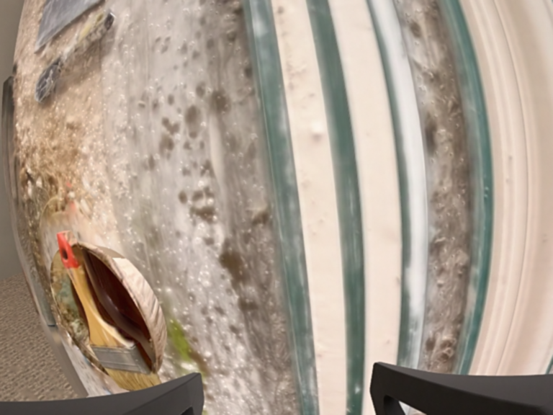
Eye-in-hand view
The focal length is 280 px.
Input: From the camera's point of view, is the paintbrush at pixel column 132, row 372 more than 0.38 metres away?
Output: nope
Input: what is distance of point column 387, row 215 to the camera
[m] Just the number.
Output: 0.205
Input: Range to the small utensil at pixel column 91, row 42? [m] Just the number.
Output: 0.254
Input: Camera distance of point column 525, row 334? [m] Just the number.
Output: 0.185
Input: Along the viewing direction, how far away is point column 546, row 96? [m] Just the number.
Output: 0.149
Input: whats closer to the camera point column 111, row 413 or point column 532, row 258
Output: point column 111, row 413
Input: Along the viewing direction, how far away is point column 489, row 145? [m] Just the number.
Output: 0.171
